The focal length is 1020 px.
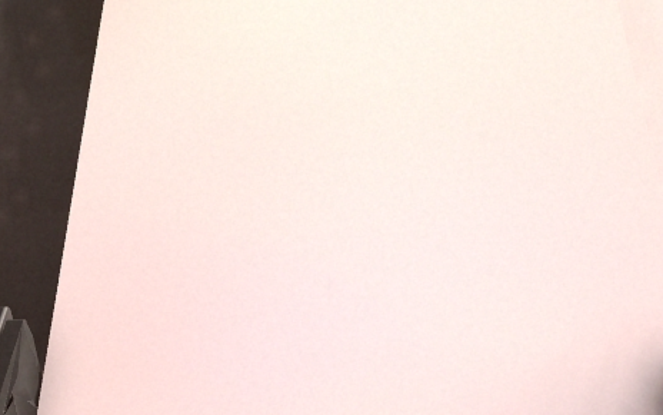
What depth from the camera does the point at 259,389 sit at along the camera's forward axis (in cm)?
12.3

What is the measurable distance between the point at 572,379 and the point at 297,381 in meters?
0.033

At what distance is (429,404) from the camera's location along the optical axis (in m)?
0.122

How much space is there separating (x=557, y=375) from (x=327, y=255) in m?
0.033

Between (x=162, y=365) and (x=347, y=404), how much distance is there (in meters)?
0.023

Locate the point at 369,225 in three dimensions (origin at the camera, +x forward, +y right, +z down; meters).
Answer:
(0.137, 0.005, 0.002)

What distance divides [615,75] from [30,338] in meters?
0.092

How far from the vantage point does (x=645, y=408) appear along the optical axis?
0.400 ft

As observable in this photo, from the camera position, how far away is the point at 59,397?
12.2 cm

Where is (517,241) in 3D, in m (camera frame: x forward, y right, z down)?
(0.136, 0.025, 0.004)

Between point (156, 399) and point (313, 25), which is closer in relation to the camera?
point (156, 399)

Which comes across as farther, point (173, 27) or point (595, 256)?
point (173, 27)

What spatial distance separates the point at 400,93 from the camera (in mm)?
151

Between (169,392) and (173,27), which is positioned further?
(173,27)

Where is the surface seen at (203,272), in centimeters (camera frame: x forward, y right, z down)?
(13.3, -1.7, 0.8)

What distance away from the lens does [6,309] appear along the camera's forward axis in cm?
11.9

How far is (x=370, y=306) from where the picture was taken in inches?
5.11

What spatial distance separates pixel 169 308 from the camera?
0.129 m

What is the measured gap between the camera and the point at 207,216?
5.42 inches

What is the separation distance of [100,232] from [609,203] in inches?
2.72
